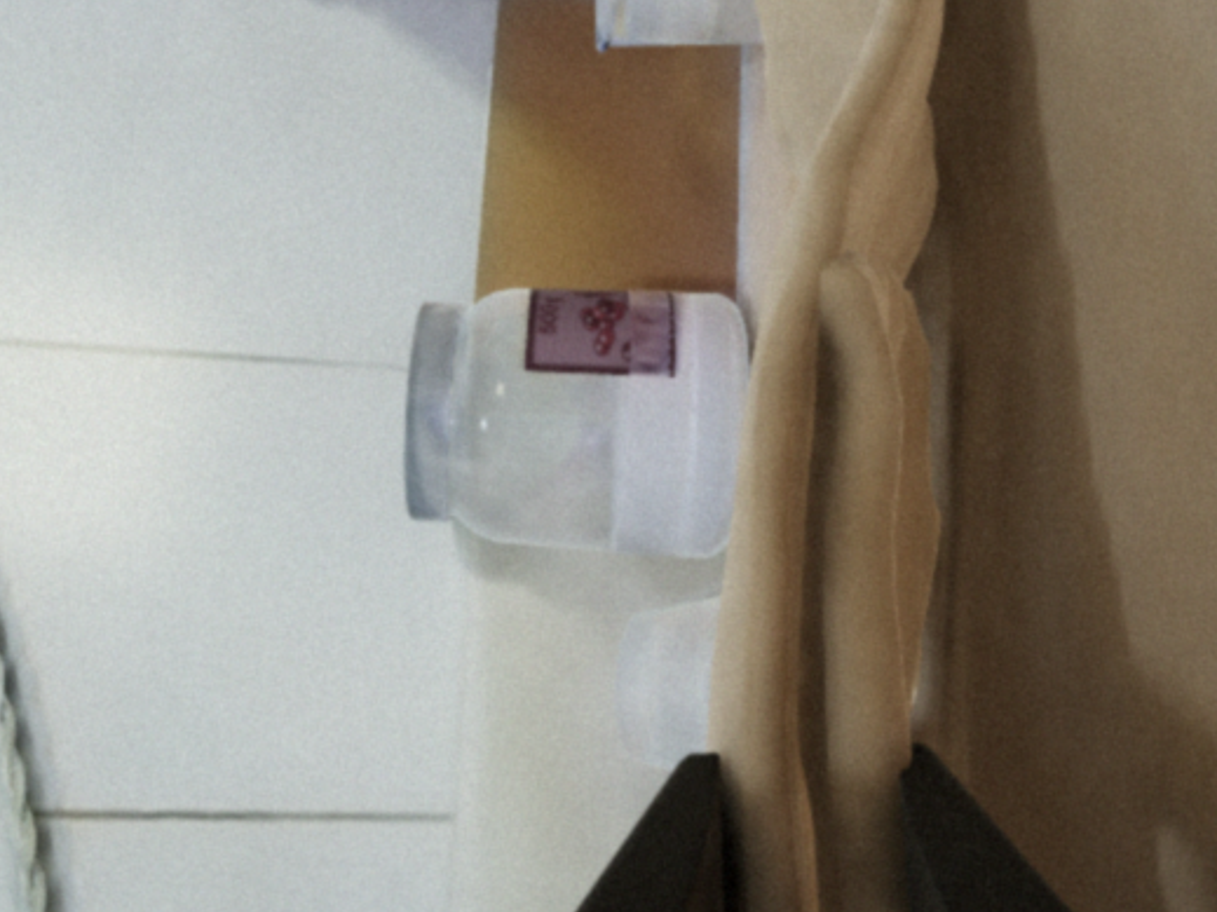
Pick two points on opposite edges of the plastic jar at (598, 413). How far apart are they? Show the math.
Real span ≈ 13.2 cm
Opposite edges: (590, 548), (606, 291)
Span in pixels = √((606 - 590)² + (548 - 291)²) = 257 px
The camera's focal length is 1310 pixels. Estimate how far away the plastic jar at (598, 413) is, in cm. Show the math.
Depth = focal length × real span / span in pixels = 1310 × 13.2 / 257 = 67.3 cm
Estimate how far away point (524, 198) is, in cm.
79.4
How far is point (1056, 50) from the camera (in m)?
0.170
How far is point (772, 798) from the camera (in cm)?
10.0
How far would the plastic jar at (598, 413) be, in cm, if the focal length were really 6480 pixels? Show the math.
Depth = focal length × real span / span in pixels = 6480 × 13.2 / 257 = 332.8 cm
